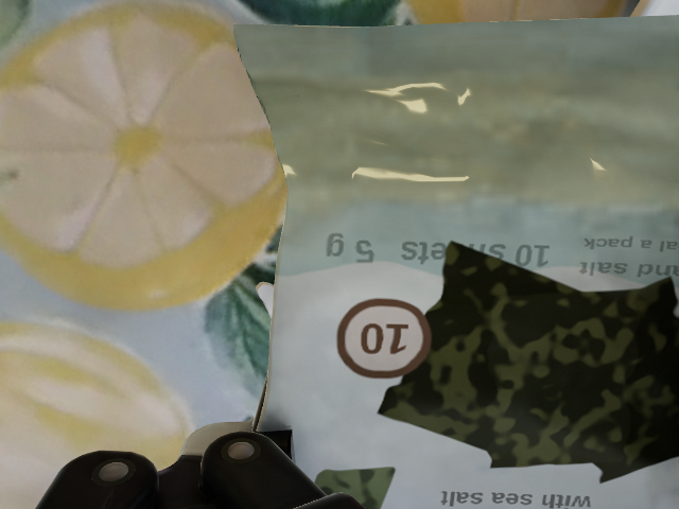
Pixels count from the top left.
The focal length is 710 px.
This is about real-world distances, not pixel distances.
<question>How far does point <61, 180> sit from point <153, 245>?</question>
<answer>about 27 mm</answer>
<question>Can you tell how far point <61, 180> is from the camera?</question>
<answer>about 169 mm</answer>
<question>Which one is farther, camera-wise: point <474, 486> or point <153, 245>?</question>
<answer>point <153, 245></answer>
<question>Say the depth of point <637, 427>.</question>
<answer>about 126 mm</answer>
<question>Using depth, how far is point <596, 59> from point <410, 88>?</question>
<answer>about 33 mm</answer>
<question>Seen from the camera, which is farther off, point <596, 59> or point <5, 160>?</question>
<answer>point <5, 160></answer>
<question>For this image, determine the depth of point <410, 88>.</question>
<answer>about 120 mm</answer>
